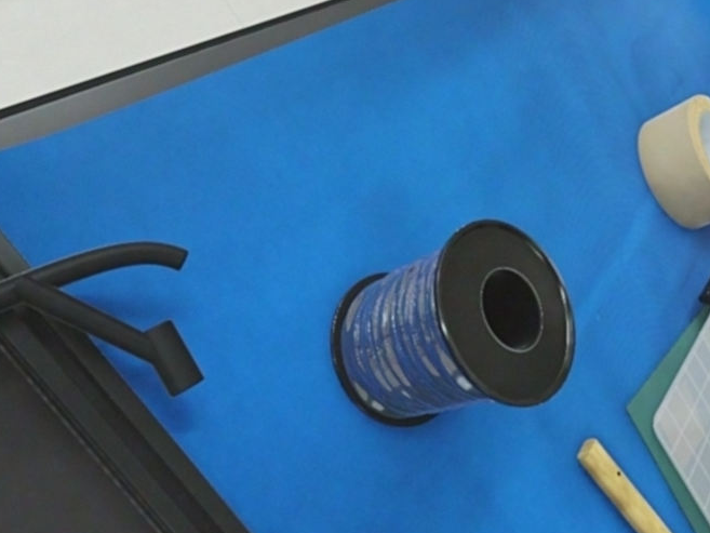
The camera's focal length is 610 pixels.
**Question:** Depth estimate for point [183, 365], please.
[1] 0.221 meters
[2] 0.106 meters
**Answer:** [1]

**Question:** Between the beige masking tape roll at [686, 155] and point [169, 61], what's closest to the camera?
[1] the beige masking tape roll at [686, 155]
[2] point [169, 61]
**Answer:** [2]

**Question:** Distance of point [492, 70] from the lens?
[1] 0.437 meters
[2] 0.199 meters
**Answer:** [1]

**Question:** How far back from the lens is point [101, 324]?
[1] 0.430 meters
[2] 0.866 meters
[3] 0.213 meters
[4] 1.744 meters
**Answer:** [3]

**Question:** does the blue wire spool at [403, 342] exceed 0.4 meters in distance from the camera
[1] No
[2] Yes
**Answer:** [1]

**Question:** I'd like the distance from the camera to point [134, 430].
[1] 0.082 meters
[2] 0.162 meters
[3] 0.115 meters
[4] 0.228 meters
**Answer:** [4]

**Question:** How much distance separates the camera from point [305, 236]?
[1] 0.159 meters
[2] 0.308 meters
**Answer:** [2]

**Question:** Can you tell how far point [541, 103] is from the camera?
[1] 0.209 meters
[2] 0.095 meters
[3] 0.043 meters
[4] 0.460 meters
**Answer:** [4]

